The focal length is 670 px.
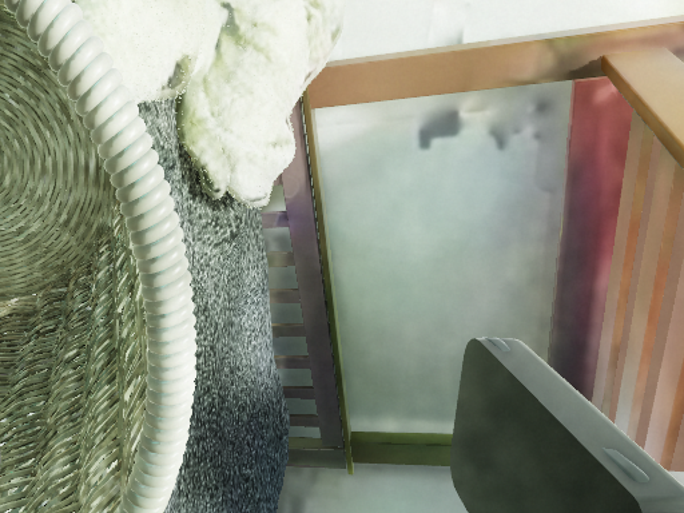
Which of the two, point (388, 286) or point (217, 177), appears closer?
point (217, 177)

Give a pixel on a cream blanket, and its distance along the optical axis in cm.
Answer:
(164,16), 72.4 cm

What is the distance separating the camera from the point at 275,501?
1.549m

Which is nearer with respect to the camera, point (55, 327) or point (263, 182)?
point (55, 327)

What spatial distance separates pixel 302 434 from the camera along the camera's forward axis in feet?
6.473

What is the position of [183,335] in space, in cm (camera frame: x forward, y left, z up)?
(16.1, 3.9, -2.0)

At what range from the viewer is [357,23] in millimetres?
1355

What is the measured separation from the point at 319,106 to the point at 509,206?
0.509 meters

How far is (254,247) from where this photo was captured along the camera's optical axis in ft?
4.385

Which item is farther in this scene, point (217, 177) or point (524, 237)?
point (524, 237)

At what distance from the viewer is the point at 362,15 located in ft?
4.420

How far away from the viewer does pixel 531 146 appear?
1478mm

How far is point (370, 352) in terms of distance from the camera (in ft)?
5.874

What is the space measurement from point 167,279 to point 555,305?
1.444 metres

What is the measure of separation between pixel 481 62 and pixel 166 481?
1.164 meters

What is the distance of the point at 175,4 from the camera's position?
2.464 ft

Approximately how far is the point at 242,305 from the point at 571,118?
0.686m

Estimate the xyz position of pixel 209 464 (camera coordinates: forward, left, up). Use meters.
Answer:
(1.016, 0.207, -0.324)
